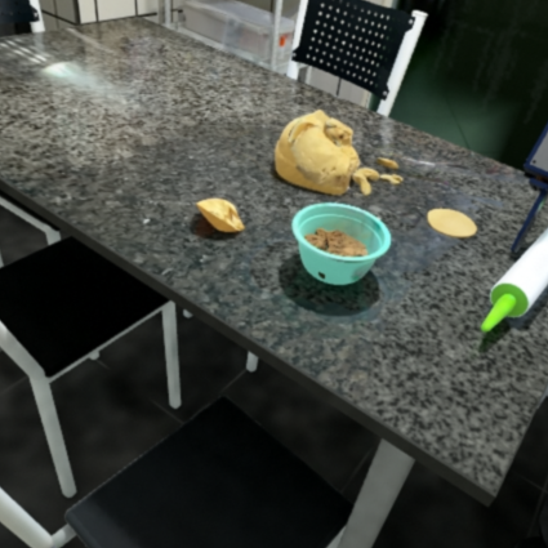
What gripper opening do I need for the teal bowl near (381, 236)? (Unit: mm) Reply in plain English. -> Looks like 112 millimetres.
